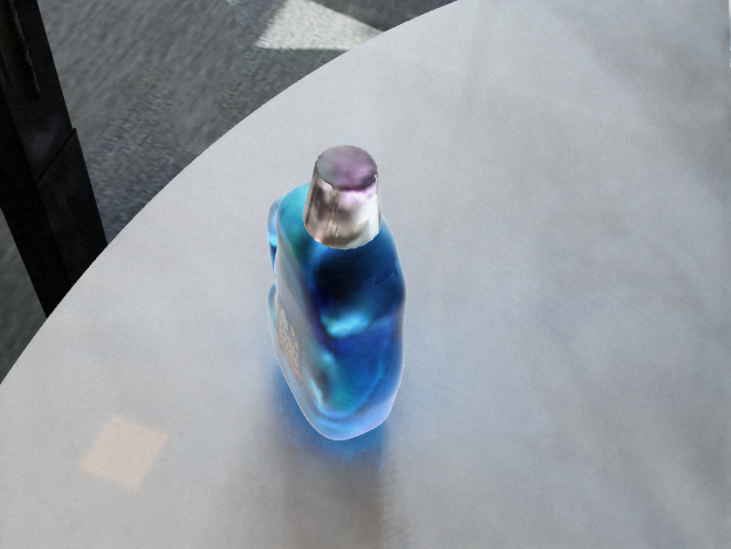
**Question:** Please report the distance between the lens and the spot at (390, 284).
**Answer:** About 25.2cm.

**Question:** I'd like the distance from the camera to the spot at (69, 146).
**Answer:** About 77.0cm.

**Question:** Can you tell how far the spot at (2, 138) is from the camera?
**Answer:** About 69.4cm.

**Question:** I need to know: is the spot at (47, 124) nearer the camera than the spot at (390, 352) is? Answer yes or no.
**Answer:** No.

